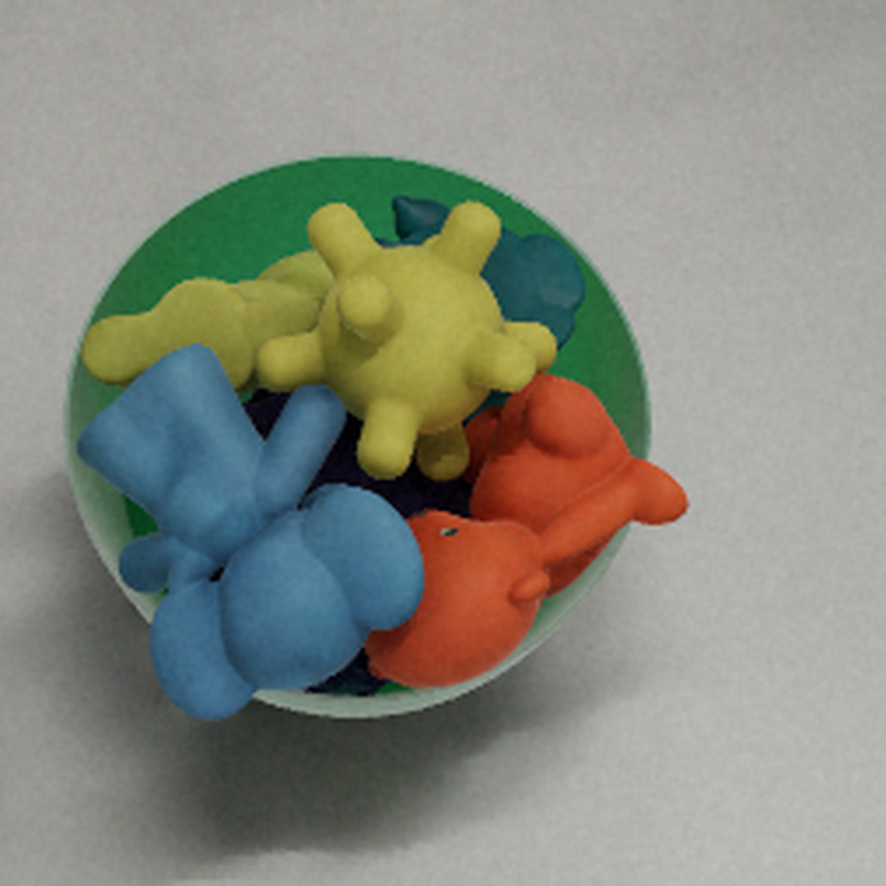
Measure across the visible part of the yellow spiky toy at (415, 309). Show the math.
Actual size ≈ 6.1 cm
Endpoints: (340, 398), (496, 214)
Size in pixels = sqrt((496 - 340)^2 + (398 - 214)^2) = 241 px
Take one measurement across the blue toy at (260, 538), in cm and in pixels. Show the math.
Actual size ≈ 9.2 cm
Endpoints: (190, 343), (313, 685)
Size in pixels = sqrt((313 - 190)^2 + (685 - 343)^2) = 363 px
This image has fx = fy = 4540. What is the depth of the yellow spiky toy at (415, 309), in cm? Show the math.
Distance = focal length * actual size / size in pixels = 4540 * 6.1 / 241 = 114.9 cm
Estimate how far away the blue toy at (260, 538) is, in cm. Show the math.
Distance = focal length * actual size / size in pixels = 4540 * 9.2 / 363 = 115.1 cm
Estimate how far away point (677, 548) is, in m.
1.255
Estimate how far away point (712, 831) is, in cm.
122.7
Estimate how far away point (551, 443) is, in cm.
114.6
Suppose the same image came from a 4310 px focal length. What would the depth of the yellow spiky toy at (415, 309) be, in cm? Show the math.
Distance = focal length * actual size / size in pixels = 4310 * 6.1 / 241 = 109.1 cm
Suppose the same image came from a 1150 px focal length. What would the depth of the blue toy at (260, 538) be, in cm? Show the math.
Distance = focal length * actual size / size in pixels = 1150 * 9.2 / 363 = 29.1 cm
